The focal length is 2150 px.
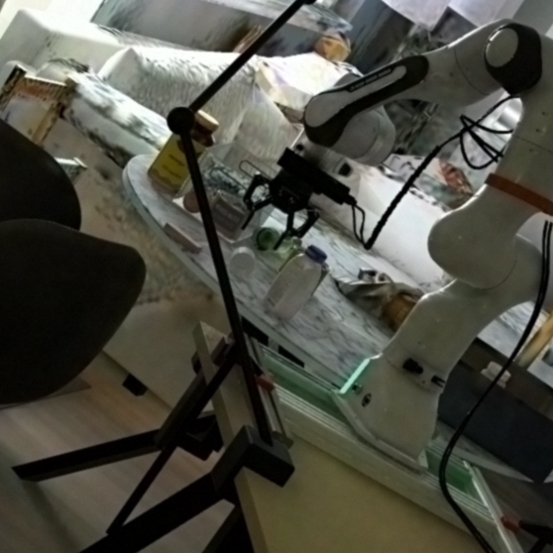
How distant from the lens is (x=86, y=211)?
5439mm

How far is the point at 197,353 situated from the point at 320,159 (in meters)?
0.466

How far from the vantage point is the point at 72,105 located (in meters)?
5.275

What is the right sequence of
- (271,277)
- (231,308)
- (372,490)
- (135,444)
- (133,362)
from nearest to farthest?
(231,308) < (372,490) < (271,277) < (135,444) < (133,362)

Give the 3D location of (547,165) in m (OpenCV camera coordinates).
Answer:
(0.435, -0.179, 3.453)

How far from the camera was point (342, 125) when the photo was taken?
3.722 metres

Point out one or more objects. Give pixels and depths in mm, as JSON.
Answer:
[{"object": "wooden block", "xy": [178, 237], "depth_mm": 3886}, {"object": "white bottle", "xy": [299, 289], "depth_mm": 3835}, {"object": "chair", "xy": [47, 290], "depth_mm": 3306}, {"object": "crumpled cloth", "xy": [383, 290], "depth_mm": 4310}]

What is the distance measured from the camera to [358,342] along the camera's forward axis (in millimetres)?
4058

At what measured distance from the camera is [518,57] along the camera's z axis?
3470mm

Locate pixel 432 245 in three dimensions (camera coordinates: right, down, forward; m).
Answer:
(0.249, -0.050, 3.438)

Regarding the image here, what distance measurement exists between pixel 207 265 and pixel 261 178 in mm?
187

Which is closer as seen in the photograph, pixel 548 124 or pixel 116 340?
pixel 548 124

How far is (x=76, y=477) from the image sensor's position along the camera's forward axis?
15.698 feet

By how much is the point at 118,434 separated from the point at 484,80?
187.5 centimetres

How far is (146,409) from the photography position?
5.491 metres

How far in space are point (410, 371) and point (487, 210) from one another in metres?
0.287

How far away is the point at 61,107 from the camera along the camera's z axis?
17.343ft

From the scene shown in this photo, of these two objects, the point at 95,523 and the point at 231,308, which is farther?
the point at 95,523
